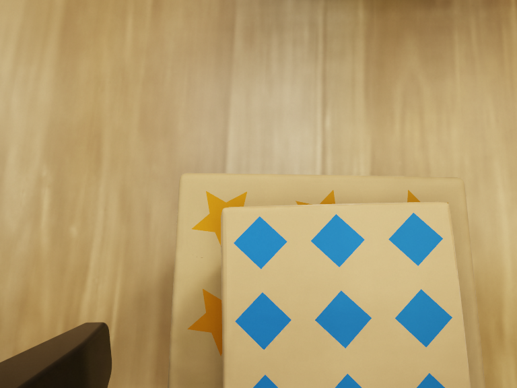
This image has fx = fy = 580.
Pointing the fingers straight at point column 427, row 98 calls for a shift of 4 centimeters right and 4 centimeters up.
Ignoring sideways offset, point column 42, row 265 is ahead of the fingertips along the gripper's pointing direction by 5 centimeters.
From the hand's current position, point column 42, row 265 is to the left.
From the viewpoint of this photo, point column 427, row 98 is 17 centimeters away.
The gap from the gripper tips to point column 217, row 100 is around 9 centimeters.
